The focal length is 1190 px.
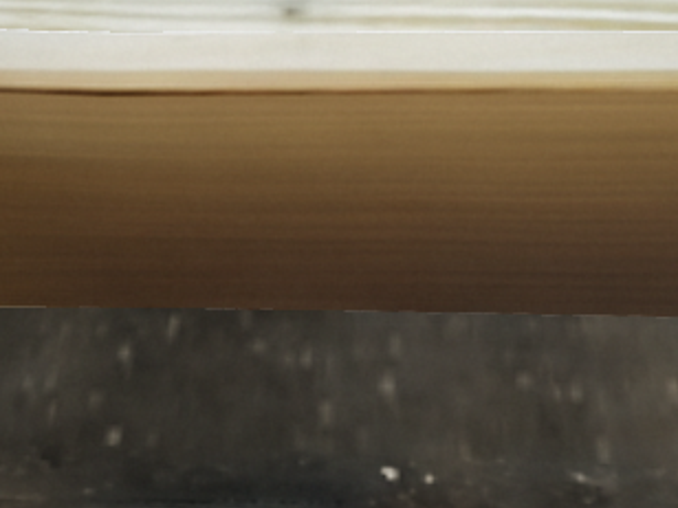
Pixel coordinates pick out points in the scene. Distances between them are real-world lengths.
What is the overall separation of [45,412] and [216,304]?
13.19 inches

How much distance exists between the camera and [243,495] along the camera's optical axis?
67.7 cm

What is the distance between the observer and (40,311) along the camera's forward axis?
742 mm

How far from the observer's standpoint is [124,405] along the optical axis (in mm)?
707

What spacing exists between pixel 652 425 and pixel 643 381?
0.029m

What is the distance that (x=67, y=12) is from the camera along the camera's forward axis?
1.178 ft

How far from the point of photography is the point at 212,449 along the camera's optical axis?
0.692 metres

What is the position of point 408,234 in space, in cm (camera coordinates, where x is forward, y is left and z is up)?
(37.2, -2.2, 0.6)

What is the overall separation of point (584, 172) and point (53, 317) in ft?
1.541

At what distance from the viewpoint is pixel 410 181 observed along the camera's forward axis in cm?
34.9

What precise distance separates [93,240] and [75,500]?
0.341 m

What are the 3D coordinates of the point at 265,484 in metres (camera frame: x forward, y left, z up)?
(0.680, 0.042, -0.131)

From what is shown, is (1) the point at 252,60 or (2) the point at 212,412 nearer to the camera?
(1) the point at 252,60

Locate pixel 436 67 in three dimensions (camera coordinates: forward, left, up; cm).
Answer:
(31.9, -2.6, 5.0)

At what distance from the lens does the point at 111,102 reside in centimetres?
31.8

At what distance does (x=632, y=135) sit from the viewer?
0.332 metres

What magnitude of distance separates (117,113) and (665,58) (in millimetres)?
149

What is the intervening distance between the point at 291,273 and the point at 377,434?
1.066ft

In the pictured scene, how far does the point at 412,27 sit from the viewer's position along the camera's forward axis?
35.5cm
